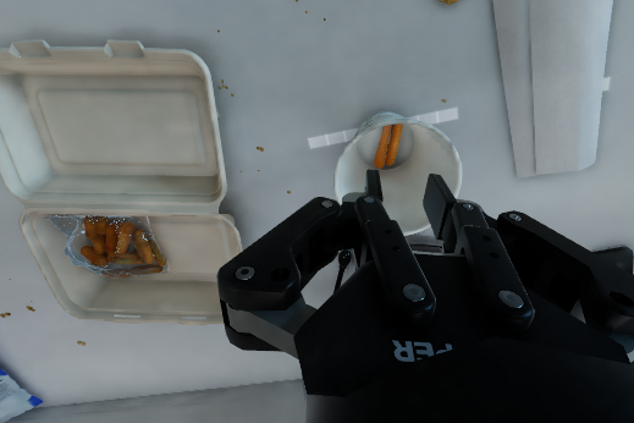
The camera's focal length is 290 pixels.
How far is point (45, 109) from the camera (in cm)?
29.8
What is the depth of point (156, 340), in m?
0.452
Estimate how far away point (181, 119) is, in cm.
29.7
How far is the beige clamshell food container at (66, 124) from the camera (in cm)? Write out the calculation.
Physical size ≈ 22.0 cm
Edges: (18, 200), (223, 162)
Size in pixels = √((223 - 18)² + (200 - 162)²) = 208 px
Distance from the camera = focal length × physical size / size in pixels = 290 × 22.0 / 208 = 30.7 cm
